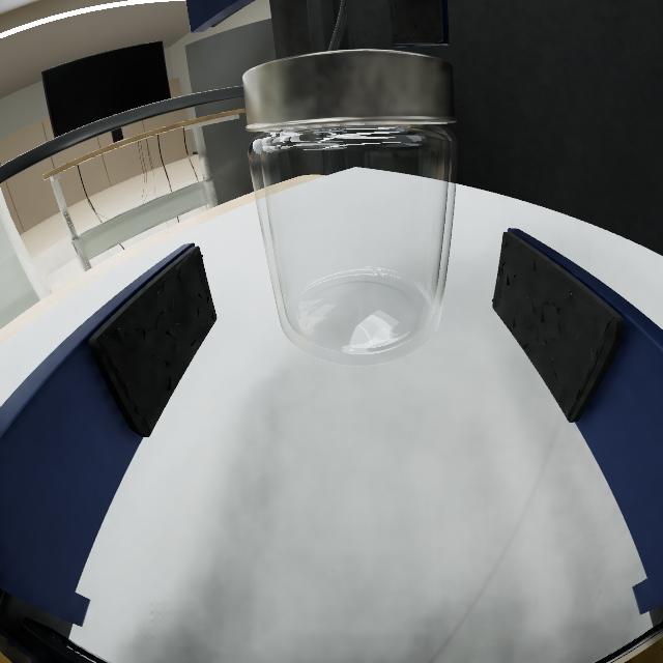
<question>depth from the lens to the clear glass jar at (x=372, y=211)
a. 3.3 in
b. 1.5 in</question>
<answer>a</answer>
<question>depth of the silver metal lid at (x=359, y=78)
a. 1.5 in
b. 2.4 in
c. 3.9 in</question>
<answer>b</answer>
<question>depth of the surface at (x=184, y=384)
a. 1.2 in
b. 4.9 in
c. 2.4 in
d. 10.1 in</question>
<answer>b</answer>
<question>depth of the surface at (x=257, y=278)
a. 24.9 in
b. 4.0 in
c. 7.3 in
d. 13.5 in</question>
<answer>c</answer>
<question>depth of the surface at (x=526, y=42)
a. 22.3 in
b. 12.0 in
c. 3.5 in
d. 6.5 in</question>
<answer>a</answer>
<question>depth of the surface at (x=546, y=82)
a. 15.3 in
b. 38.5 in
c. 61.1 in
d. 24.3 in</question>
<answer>d</answer>
